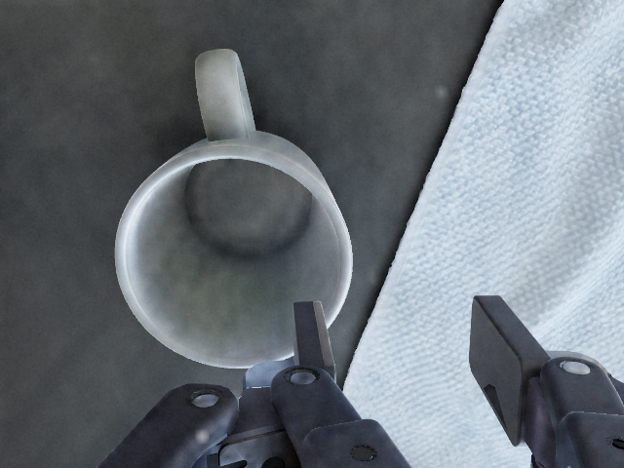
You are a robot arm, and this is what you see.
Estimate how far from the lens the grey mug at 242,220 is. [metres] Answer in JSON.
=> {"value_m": 0.341}
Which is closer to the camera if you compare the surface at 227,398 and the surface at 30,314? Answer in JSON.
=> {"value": "surface at 227,398"}
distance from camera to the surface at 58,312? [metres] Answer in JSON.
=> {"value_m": 0.364}
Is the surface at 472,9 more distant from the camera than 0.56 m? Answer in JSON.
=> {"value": false}
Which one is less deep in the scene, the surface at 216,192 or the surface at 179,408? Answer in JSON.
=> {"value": "surface at 179,408"}
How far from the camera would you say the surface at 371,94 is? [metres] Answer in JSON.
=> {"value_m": 0.331}
